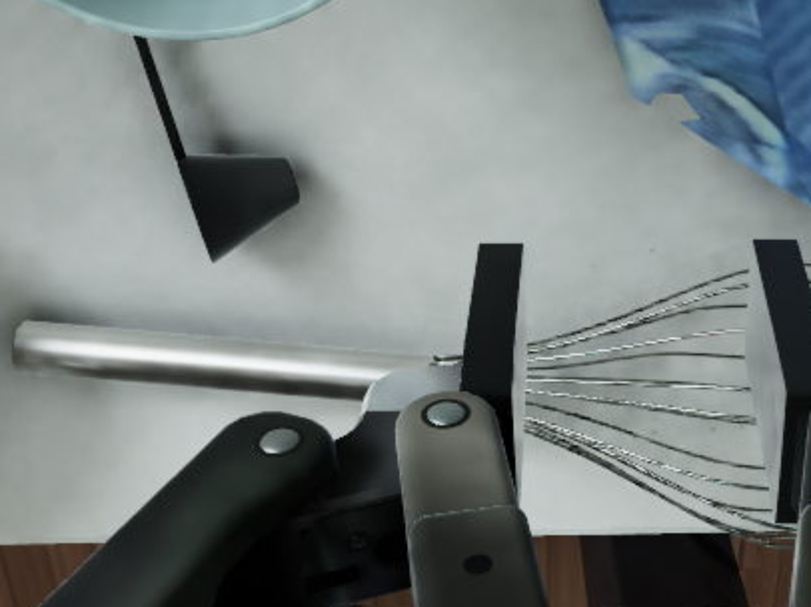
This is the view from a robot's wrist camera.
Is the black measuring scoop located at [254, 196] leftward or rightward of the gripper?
From what I can see, left.
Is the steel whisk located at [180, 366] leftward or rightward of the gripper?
From what I can see, left.
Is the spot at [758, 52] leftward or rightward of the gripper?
From what I can see, right.
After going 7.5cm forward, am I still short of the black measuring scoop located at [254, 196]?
yes
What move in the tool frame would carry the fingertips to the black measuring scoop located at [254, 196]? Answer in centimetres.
In the end effector's own frame, reaching the black measuring scoop located at [254, 196] takes a move of 9.9cm left, 5.8cm down and 14.8cm forward.
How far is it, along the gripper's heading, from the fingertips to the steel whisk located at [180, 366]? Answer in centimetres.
Still 14.6cm.
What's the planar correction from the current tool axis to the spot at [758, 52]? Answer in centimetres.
The alignment correction needed for the spot at [758, 52] in the gripper's own frame is 4.0cm right and 2.5cm down.
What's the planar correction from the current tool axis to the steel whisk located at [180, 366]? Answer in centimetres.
It's 12.8cm left and 11.4cm down in the gripper's frame.
